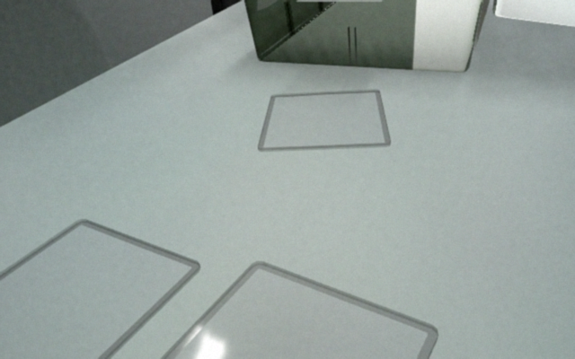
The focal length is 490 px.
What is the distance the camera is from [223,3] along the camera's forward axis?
111.4 cm

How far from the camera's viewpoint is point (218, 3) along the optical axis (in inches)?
42.45

